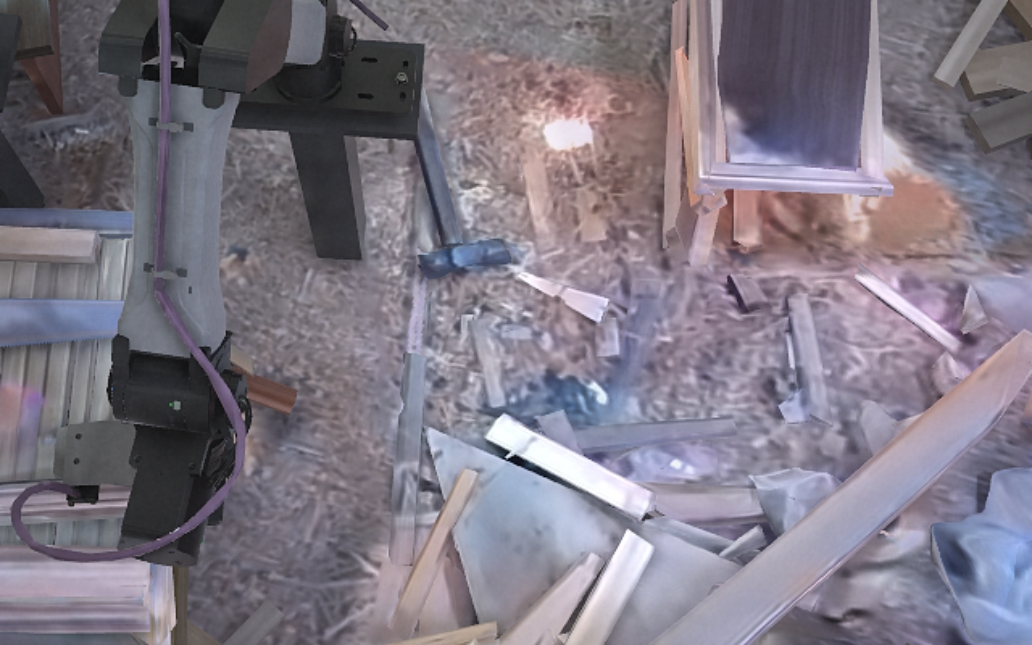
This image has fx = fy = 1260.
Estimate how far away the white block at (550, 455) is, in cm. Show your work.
Real span ≈ 22.4 cm
Edge pixels: (490, 423), (654, 511)
Span in the image = √((654 − 490)² + (511 − 423)²) = 186 px
Depth = focal length × real span ÷ span in the image = 1260 × 22.4 ÷ 186 = 151.7 cm
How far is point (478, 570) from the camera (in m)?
1.39
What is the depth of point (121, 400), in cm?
83.9
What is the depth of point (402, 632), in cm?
137.6
